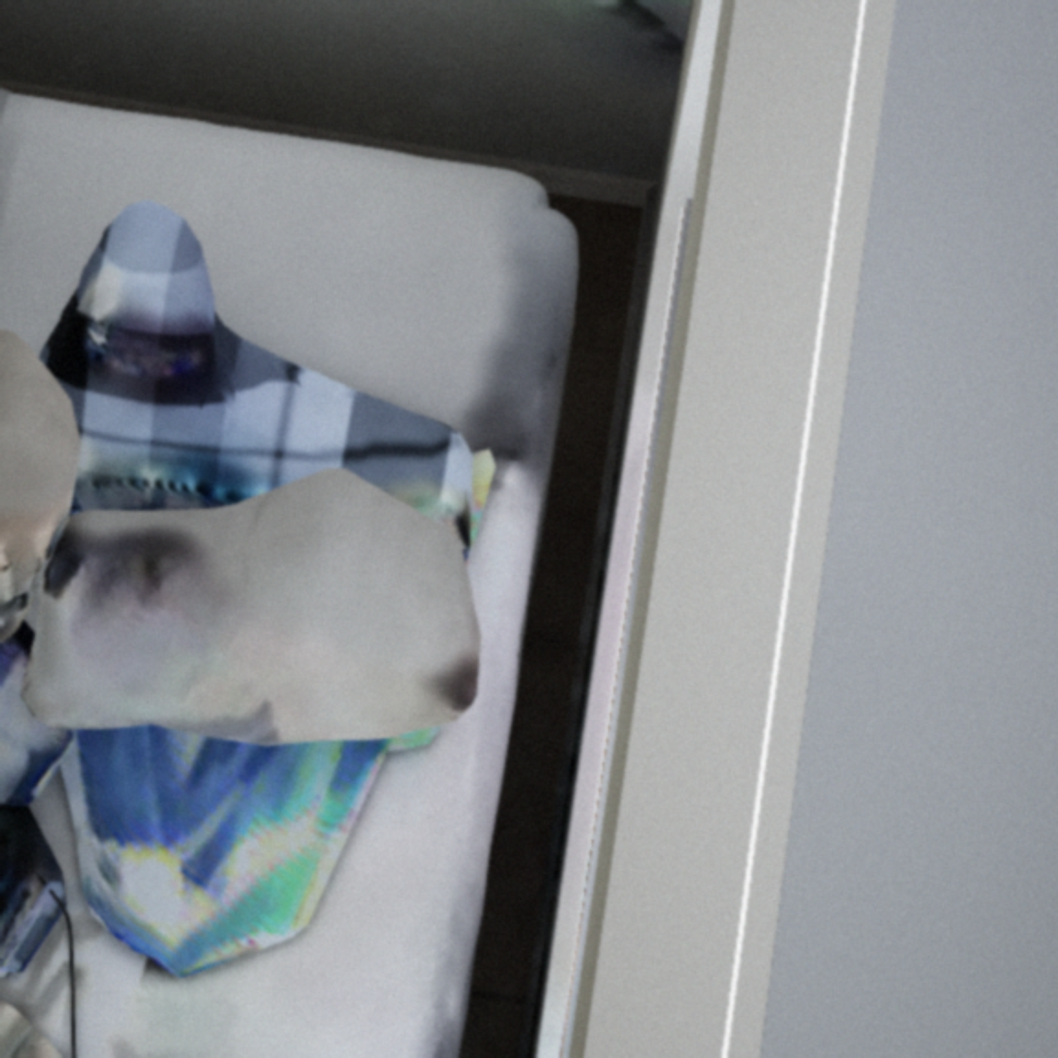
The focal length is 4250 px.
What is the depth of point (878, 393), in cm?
319.5
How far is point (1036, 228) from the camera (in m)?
3.253
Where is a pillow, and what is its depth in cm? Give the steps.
Pixel: (259, 640)
Endpoints: (36, 623), (471, 596)
Apparent span = √((471 - 36)² + (623 - 596)²) = 436 px
Physical span ≈ 44.3 cm
Depth = focal length · physical span / apparent span = 4250 · 44.3 / 436 = 431.8 cm
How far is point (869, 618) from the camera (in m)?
3.134
